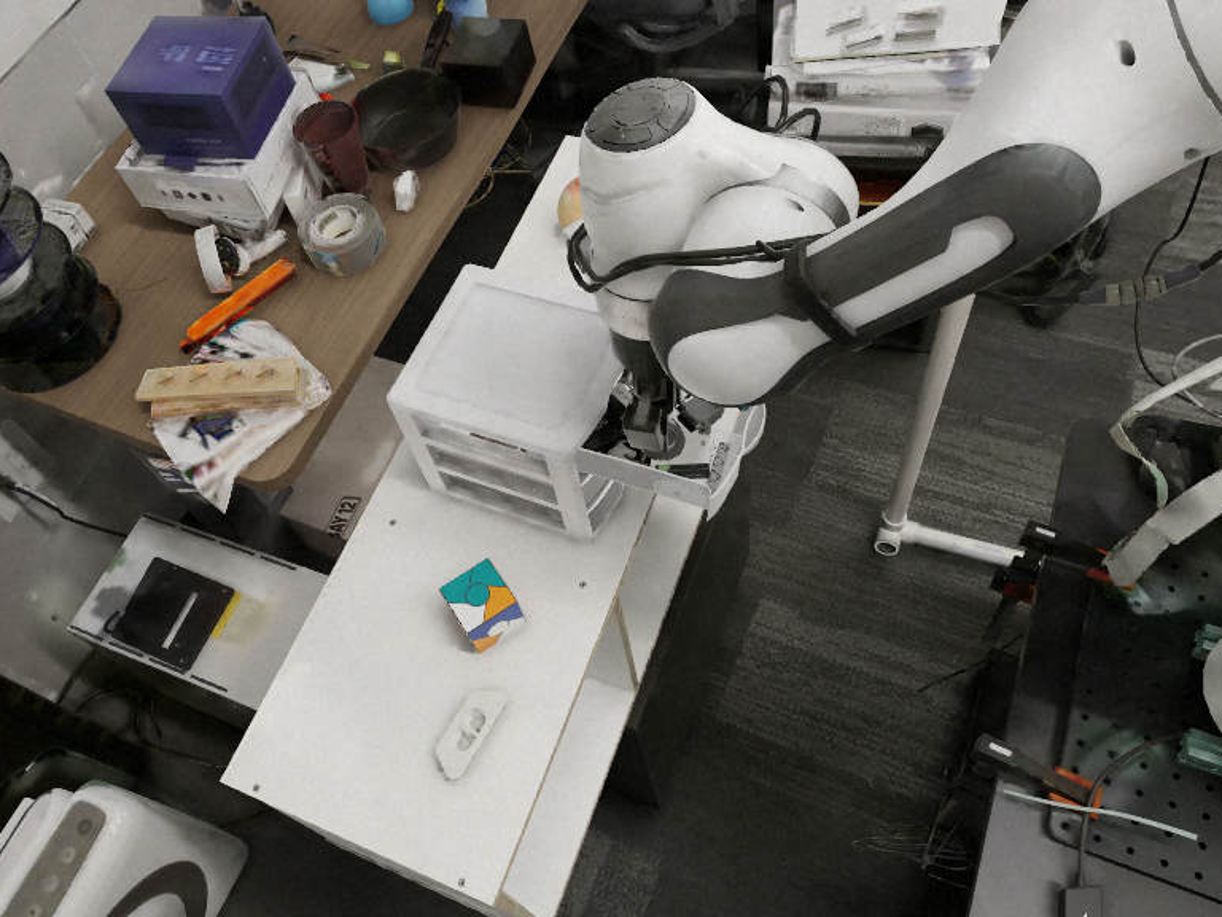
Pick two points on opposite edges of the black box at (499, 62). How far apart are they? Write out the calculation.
Real span ≈ 15.1 cm
Opposite edges: (440, 59), (534, 65)
Span in pixels = √((534 - 440)² + (65 - 59)²) = 94 px
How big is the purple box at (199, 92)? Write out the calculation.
Real span ≈ 23.9 cm
Opposite edges: (105, 92), (290, 92)
Span in pixels = 290 - 105 = 185 px
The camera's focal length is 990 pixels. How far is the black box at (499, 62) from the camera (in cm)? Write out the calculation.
Depth = focal length · real span / span in pixels = 990 · 15.1 / 94 = 159.0 cm
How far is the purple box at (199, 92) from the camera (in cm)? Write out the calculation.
Depth = focal length · real span / span in pixels = 990 · 23.9 / 185 = 127.9 cm
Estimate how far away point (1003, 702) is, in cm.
157.4
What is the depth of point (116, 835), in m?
1.329
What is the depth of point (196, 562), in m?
1.611
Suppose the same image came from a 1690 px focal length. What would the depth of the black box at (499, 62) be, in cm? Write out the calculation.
Depth = focal length · real span / span in pixels = 1690 · 15.1 / 94 = 271.5 cm
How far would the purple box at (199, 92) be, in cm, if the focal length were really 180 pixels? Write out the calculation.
Depth = focal length · real span / span in pixels = 180 · 23.9 / 185 = 23.3 cm
